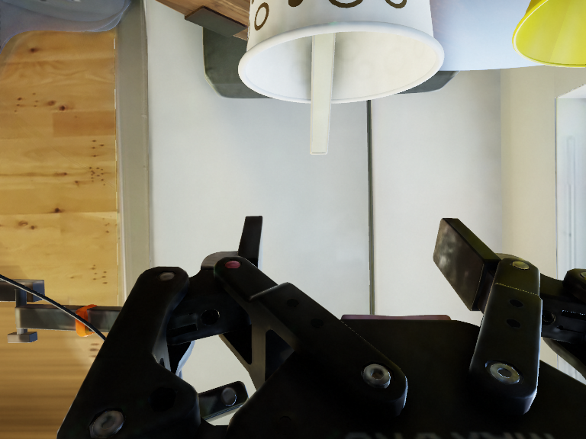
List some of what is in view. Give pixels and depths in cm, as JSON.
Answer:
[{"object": "spoon", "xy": [318, 139], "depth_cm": 21.7}]

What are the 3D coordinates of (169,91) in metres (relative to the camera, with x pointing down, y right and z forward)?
(-0.543, -0.523, 1.613)

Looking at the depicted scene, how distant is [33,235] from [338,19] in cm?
189.1

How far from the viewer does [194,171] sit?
5.292 feet

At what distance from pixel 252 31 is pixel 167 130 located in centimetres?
158.0

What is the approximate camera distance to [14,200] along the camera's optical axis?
163.8 centimetres

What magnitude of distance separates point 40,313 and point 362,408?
54.3 cm

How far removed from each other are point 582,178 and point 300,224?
1.006 m

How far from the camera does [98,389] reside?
0.240 feet

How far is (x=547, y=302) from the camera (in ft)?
0.383

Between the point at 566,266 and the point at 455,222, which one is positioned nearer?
the point at 455,222

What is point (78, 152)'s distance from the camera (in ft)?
5.354

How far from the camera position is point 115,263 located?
64.21 inches

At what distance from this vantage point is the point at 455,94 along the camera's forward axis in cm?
160.7

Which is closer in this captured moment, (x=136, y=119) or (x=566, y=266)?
(x=566, y=266)

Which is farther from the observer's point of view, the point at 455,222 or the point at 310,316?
the point at 455,222

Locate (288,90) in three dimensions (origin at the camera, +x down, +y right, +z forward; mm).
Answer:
(-69, -2, 204)

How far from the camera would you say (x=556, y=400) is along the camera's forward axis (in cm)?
7.7
